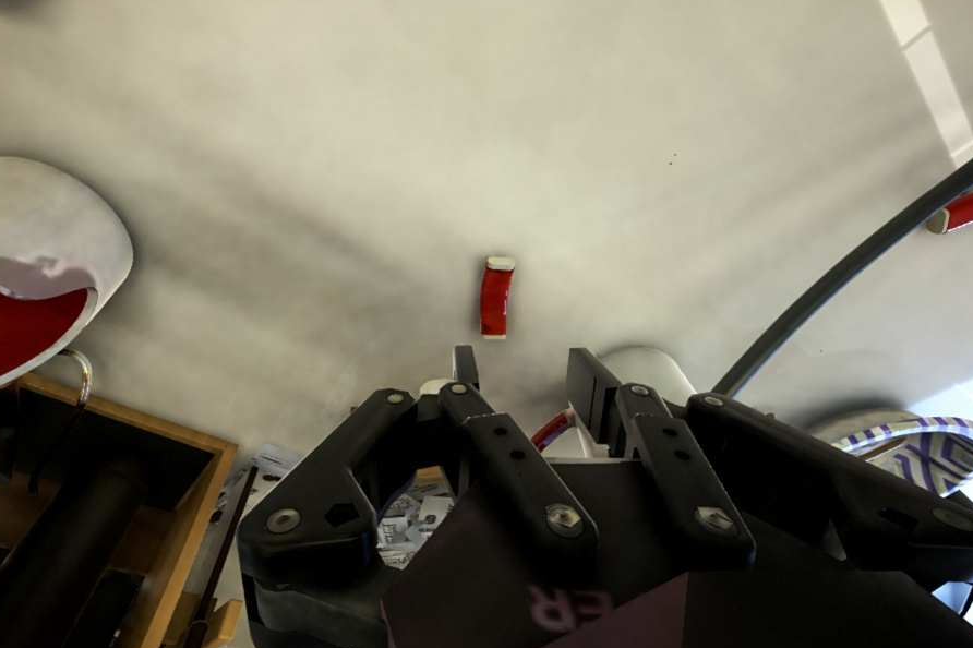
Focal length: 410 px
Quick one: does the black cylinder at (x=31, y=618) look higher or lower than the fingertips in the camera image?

Lower

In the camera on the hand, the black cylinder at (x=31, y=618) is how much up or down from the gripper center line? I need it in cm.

15.7 centimetres down

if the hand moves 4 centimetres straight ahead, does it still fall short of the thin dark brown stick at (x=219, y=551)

Yes

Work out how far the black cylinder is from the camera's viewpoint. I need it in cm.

Approximately 23.1 centimetres

